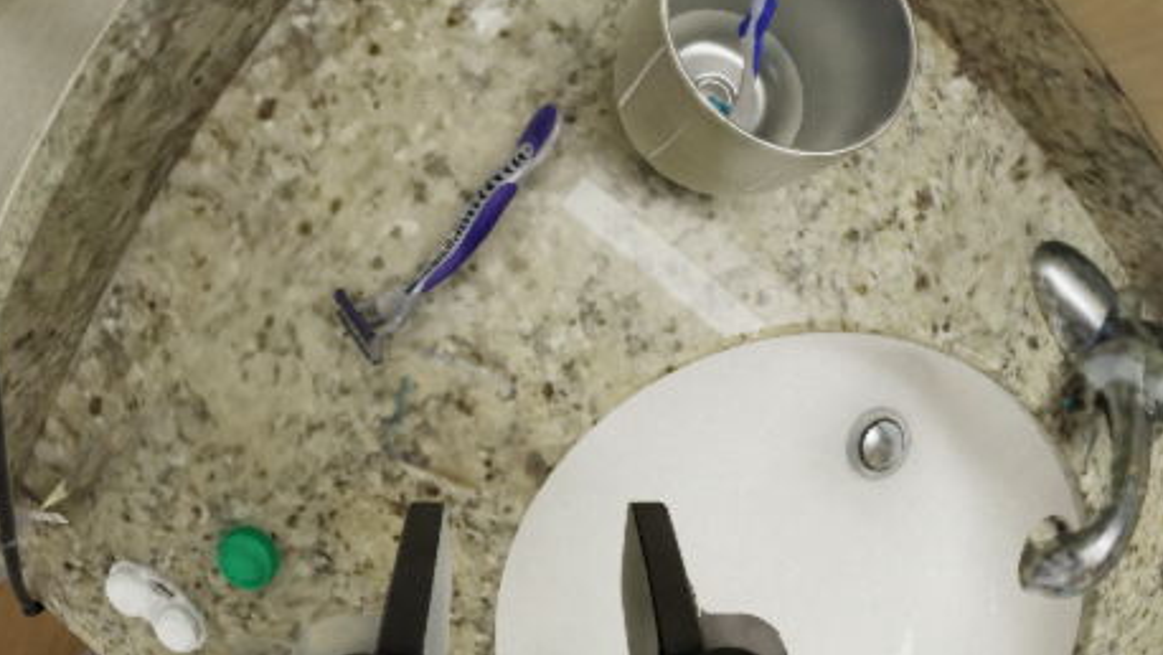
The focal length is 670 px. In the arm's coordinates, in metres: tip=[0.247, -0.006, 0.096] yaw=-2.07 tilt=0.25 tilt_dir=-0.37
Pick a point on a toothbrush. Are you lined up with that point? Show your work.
Toothbrush: pixel (752, 31)
Spot straight below the gripper: (537, 385)
Error right in the picture ~ 0.068 m
Error up in the picture ~ 0.128 m
Picture right, in the arm's axes = (cos(yaw), sin(yaw)) = (cos(-2.07), sin(-2.07)) = (-0.479, -0.878)
Picture up, in the arm's axes = (-sin(yaw), cos(yaw)) = (0.878, -0.479)
Move = error right * picture right + error up * picture up = 0.068 * (-0.479, -0.878) + 0.128 * (0.878, -0.479) = (0.080, -0.121) m
New position = tip + move = (0.247, -0.006) + (0.080, -0.121) = (0.327, -0.127) m
Distance to move = sqrt(0.080**2 + (-0.121)**2) = 0.145 m
Lined up (within 0.02 m)? 0.145 >= 0.02, so no
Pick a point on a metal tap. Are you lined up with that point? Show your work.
Metal tap: pixel (1055, 564)
Spot straight below the gripper: (537, 385)
Error right in the picture ~ 0.233 m
Error up in the picture ~ -0.066 m
Picture right, in the arm's axes = (cos(yaw), sin(yaw)) = (cos(-2.07), sin(-2.07)) = (-0.479, -0.878)
Picture up, in the arm's axes = (-sin(yaw), cos(yaw)) = (0.878, -0.479)
Move = error right * picture right + error up * picture up = 0.233 * (-0.479, -0.878) + (-0.066) * (0.878, -0.479) = (-0.170, -0.173) m
New position = tip + move = (0.247, -0.006) + (-0.170, -0.173) = (0.077, -0.179) m
Distance to move = sqrt((-0.170)**2 + (-0.173)**2) = 0.243 m
Lined up (within 0.02 m)? 0.243 >= 0.02, so no
